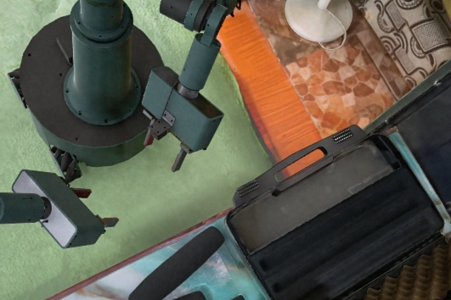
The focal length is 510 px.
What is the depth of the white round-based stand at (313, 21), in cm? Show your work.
Real span ≈ 27.6 cm
Edge pixels: (287, 21), (351, 21)
Apparent span = 351 − 287 = 64 px
Depth = focal length × real span ÷ apparent span = 510 × 27.6 ÷ 64 = 219.9 cm
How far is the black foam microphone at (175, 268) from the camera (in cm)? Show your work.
Real span ≈ 5.5 cm
Edge pixels: (167, 258), (185, 280)
Apparent span = √((185 − 167)² + (280 − 258)²) = 28 px
Depth = focal length × real span ÷ apparent span = 510 × 5.5 ÷ 28 = 100.2 cm
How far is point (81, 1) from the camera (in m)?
1.181
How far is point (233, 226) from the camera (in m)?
1.070
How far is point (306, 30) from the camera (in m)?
2.113
